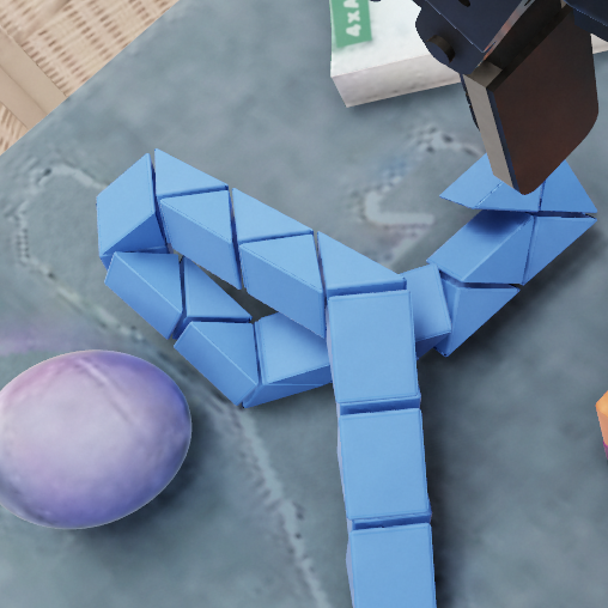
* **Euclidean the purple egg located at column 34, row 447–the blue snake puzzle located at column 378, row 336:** 11.1 centimetres
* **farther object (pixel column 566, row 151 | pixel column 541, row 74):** Pixel column 566, row 151
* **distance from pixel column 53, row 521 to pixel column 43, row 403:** 3.8 centimetres
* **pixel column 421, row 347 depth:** 30.4 centimetres
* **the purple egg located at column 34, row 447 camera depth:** 29.1 centimetres
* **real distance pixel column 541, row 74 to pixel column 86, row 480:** 19.4 centimetres
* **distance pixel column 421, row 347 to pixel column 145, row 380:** 8.9 centimetres
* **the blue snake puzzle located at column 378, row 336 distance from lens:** 27.0 centimetres
